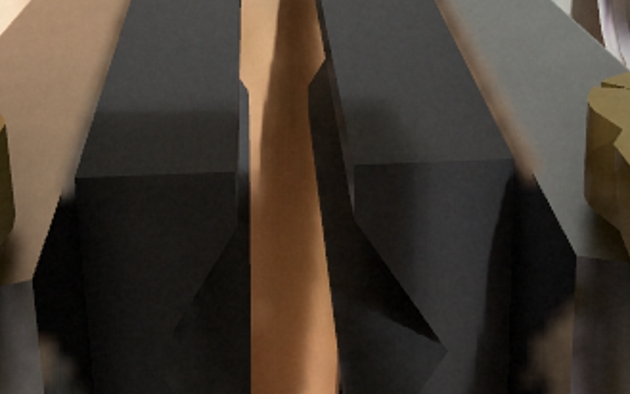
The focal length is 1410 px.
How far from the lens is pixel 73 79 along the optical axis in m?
0.08

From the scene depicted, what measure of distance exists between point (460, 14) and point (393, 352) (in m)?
0.02

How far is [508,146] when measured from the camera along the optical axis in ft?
0.22

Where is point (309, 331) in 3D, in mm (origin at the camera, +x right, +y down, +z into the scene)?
(-1, 13, 141)

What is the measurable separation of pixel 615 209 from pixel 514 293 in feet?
0.05

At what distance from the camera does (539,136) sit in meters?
0.07

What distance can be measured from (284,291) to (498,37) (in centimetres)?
6.3

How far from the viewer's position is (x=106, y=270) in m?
0.07

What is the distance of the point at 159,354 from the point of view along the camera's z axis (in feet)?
0.23

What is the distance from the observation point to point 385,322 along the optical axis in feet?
0.26

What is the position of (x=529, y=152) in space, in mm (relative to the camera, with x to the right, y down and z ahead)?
(10, -2, 65)

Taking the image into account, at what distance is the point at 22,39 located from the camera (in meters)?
0.09

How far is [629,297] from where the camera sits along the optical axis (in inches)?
2.10

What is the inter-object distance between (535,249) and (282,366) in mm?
81

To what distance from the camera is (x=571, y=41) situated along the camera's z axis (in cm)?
8.1

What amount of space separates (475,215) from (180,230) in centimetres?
1.4

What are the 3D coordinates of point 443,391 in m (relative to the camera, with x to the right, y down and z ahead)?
(0.006, 0.010, 0.071)

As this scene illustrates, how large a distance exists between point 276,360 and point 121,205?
0.250 feet
